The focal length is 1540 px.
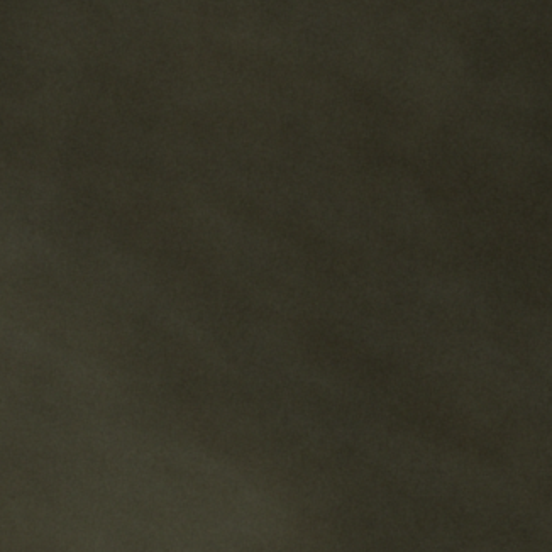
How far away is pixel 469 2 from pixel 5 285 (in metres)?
0.058

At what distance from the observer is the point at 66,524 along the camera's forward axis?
0.175 metres

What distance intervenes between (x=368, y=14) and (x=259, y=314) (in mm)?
34

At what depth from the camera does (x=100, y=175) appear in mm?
163

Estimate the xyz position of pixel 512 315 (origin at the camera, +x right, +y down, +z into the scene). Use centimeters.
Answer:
(2.6, 0.4, 16.6)

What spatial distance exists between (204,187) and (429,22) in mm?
29

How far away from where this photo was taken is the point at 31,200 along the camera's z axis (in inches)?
6.47

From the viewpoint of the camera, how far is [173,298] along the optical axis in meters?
0.167

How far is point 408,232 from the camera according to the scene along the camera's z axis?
0.163 metres

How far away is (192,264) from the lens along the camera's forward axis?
16.6 cm

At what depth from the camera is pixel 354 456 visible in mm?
171

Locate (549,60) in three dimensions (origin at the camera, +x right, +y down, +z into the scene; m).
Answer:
(0.028, -0.022, 0.158)

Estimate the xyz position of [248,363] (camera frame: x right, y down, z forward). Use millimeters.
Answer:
(-3, 10, 168)

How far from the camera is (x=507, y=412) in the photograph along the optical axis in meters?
0.169

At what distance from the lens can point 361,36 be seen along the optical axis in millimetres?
158
